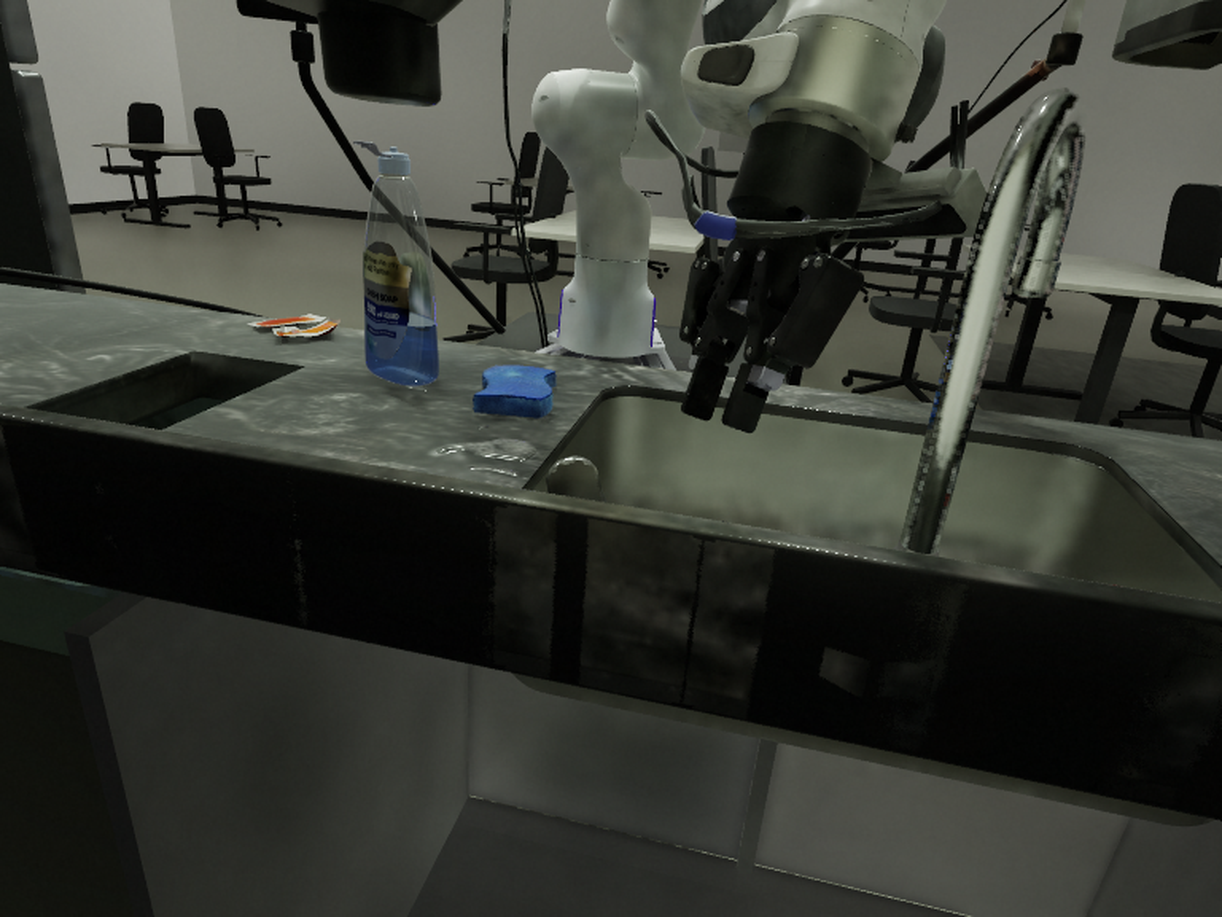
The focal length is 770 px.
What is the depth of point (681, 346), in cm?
155.3
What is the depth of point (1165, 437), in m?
0.848
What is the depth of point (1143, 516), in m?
0.703
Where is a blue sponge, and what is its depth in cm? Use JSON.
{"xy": [527, 390], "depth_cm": 77.5}
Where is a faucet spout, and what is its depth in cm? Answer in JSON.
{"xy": [1057, 153], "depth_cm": 40.3}
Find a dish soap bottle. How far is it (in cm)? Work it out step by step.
Location: (412, 303)
Opposite edges: (398, 173), (402, 384)
Size in the image = sqrt((402 - 398)**2 + (384 - 173)**2) = 211 px
Physical size ~ 21.2 cm
Distance from the camera = focal length * physical size / size in the image = 770 * 21.2 / 211 = 77.4 cm
